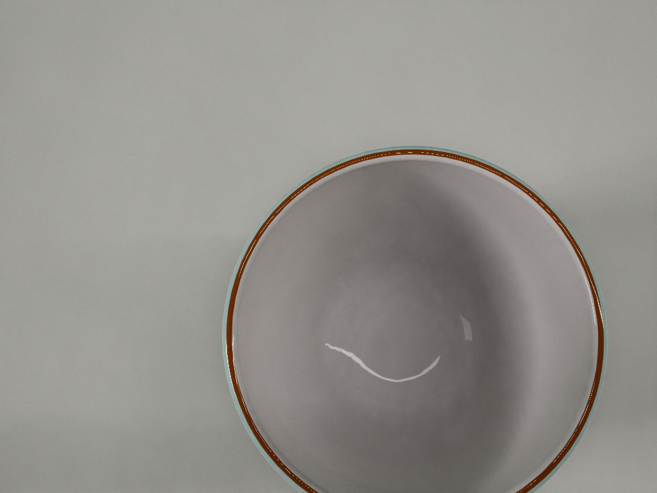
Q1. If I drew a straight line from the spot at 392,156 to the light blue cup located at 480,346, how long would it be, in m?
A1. 0.077m

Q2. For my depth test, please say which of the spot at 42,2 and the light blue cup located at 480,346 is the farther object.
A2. the spot at 42,2

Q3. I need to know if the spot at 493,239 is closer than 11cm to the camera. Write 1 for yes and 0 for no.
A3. 0

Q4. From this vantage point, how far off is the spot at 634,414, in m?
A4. 0.216m

